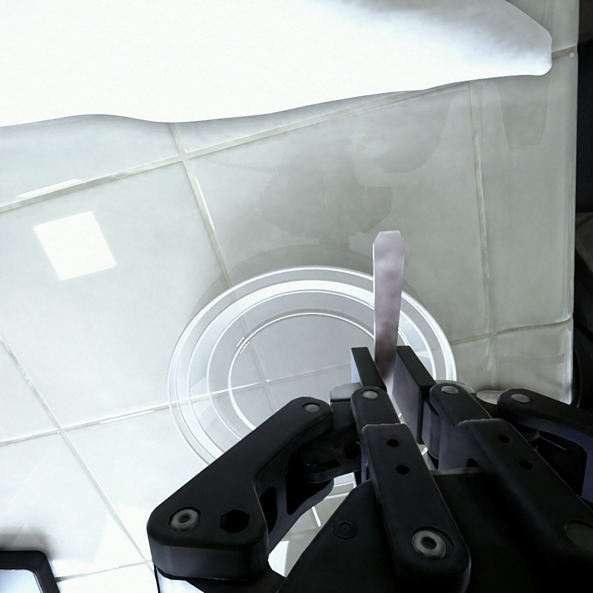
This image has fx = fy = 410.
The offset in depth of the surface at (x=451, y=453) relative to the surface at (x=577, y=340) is -30 inches.
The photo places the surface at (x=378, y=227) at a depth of 9 inches.
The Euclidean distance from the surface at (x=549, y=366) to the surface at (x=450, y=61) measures 8 inches.
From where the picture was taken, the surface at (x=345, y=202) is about 9 inches away.
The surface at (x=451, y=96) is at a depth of 8 inches.
